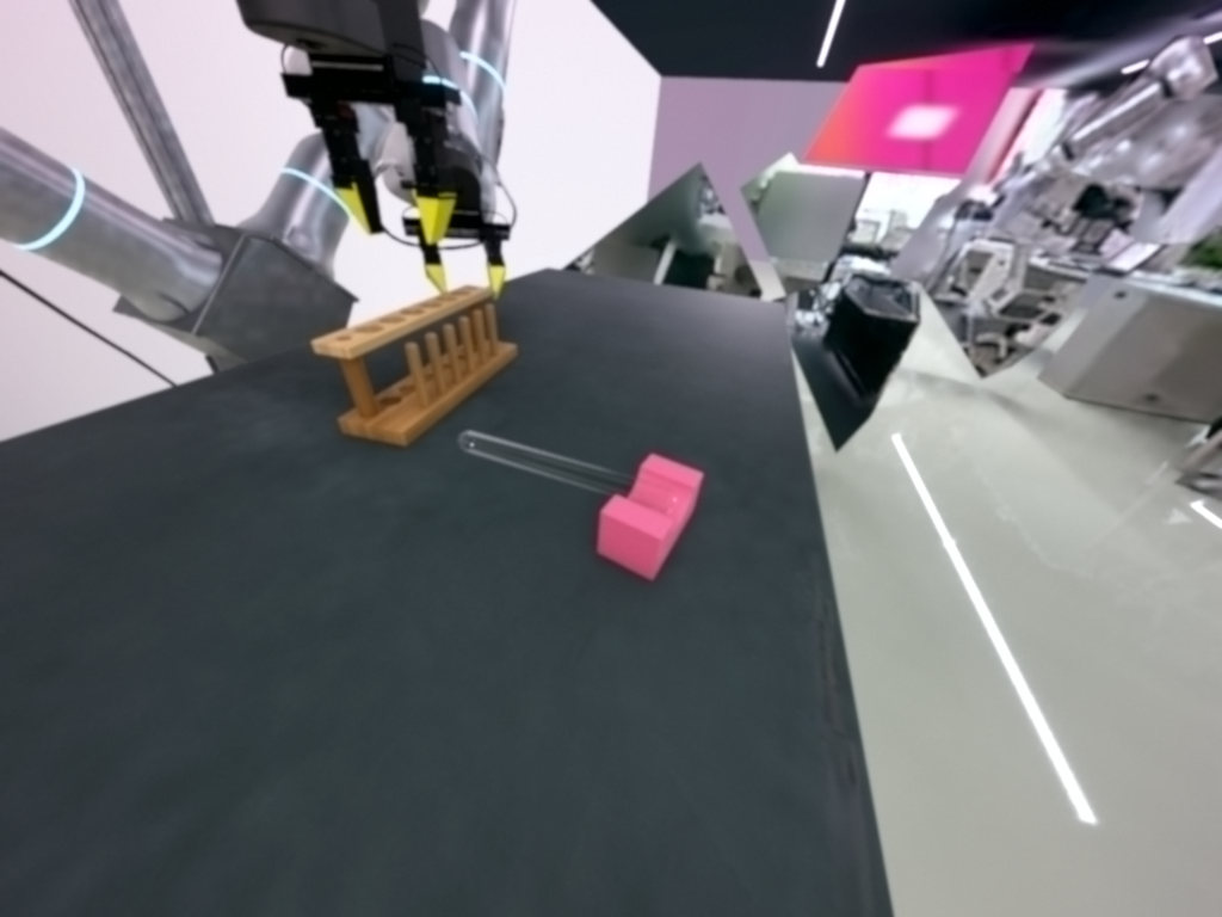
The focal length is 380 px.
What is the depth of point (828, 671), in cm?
20.7
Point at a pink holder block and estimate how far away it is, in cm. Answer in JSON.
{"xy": [648, 533], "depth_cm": 22.6}
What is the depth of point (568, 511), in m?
0.290
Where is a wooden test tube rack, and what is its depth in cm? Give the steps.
Position in the image: (431, 401)
Endpoints: (399, 308), (440, 418)
Apparent size = sqrt((440 - 399)^2 + (418 - 308)^2) = 117 px
Physical size ≈ 12.0 cm
Distance from the camera = focal length * physical size / apparent size = 380 * 12.0 / 117 = 39.0 cm
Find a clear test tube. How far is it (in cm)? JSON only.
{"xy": [625, 482], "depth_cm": 26.5}
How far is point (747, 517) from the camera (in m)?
0.301
